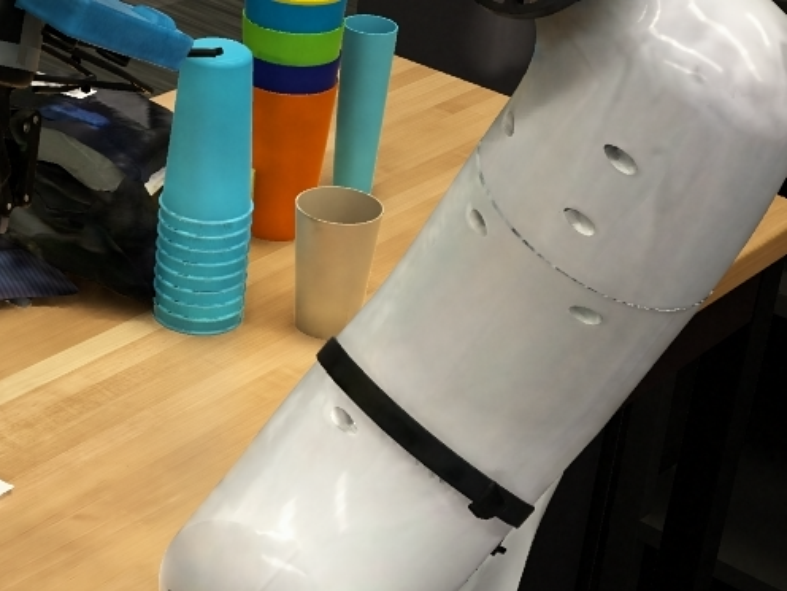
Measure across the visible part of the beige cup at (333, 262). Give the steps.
Real span ≈ 6.3 cm
Edges: (295, 262), (372, 263)
Apparent span = √((372 - 295)² + (263 - 262)²) = 77 px
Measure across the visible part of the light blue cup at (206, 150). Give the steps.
Real span ≈ 14.7 cm
Edges: (206, 38), (206, 225)
Apparent span = 225 - 38 = 187 px
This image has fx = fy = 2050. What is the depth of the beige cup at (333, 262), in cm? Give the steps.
Distance = focal length × real span / apparent span = 2050 × 6.3 / 77 = 167.7 cm
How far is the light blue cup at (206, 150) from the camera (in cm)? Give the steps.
Distance = focal length × real span / apparent span = 2050 × 14.7 / 187 = 161.1 cm
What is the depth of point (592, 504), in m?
2.640
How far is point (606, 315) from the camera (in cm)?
78.2
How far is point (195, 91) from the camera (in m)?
1.585
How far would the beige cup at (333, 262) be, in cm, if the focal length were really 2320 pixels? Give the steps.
Distance = focal length × real span / apparent span = 2320 × 6.3 / 77 = 189.8 cm
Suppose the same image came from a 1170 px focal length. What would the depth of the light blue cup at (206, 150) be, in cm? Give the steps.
Distance = focal length × real span / apparent span = 1170 × 14.7 / 187 = 92.0 cm
